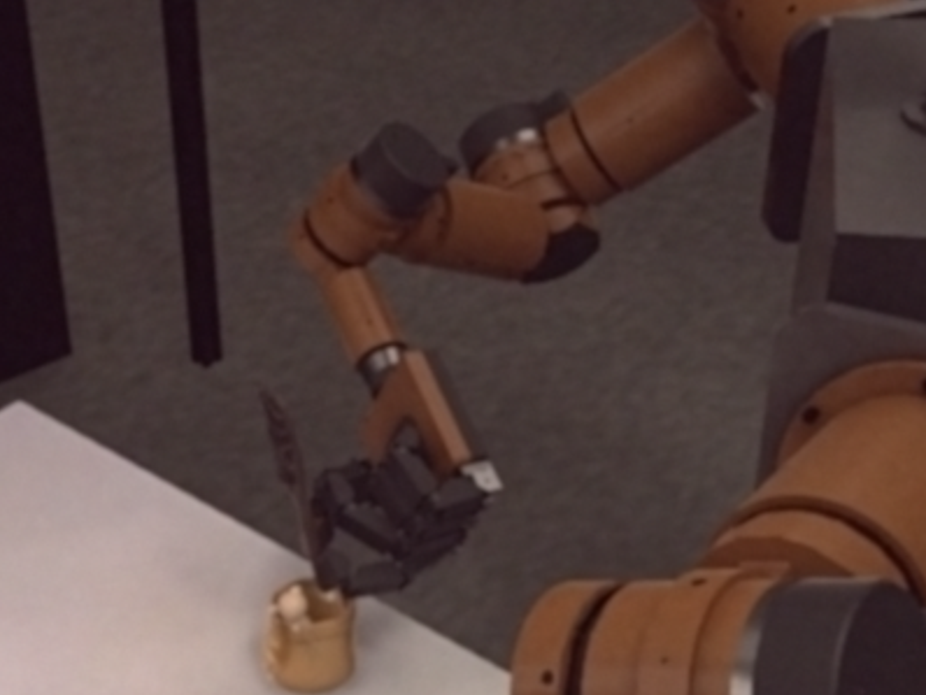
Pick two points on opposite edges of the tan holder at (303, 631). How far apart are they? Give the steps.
Physical size ≈ 8.0 cm
Edge pixels: (265, 635), (355, 635)
Size in pixels = 355 - 265 = 90 px
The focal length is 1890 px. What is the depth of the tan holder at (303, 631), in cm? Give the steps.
Depth = focal length * physical size / size in pixels = 1890 * 8.0 / 90 = 168.0 cm
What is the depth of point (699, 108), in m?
1.77
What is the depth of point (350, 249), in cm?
169.6
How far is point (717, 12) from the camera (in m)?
1.70
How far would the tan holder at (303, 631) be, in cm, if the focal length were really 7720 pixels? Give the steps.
Depth = focal length * physical size / size in pixels = 7720 * 8.0 / 90 = 686.2 cm
